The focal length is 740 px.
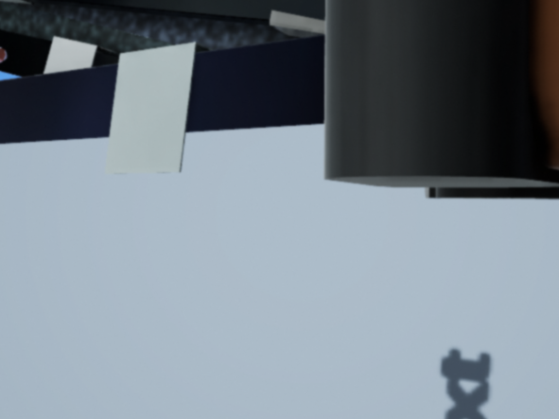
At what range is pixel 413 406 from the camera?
9.5 centimetres

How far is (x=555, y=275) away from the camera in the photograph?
0.283ft

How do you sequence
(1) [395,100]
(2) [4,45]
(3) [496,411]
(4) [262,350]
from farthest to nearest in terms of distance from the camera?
(2) [4,45] > (4) [262,350] > (3) [496,411] > (1) [395,100]

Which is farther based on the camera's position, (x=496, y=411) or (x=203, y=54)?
(x=203, y=54)

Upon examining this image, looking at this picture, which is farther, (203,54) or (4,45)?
(4,45)

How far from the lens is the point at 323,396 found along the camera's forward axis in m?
0.10

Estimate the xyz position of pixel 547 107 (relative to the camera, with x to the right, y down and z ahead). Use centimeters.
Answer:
(1.4, -0.5, 3.9)

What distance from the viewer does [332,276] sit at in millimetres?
104

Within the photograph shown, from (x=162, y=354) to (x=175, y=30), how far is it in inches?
4.51

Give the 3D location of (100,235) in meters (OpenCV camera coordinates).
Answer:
(-0.032, 0.005, 0.133)

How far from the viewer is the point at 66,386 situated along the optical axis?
5.26 inches

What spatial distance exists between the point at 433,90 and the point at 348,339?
0.227ft

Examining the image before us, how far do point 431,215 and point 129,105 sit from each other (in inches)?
2.40

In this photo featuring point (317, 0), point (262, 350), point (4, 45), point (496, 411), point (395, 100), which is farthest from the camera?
point (4, 45)

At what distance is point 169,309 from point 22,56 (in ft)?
0.44

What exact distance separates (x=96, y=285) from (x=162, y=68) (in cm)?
4.0

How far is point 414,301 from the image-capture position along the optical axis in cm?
9.6

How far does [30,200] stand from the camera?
0.14 metres

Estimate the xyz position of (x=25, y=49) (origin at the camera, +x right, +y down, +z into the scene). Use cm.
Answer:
(-7.6, -4.8, 22.5)

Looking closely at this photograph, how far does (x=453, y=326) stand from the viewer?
0.305 feet

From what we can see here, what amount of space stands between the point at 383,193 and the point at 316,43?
0.085 feet

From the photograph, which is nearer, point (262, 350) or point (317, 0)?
point (262, 350)

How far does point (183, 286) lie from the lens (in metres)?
0.12
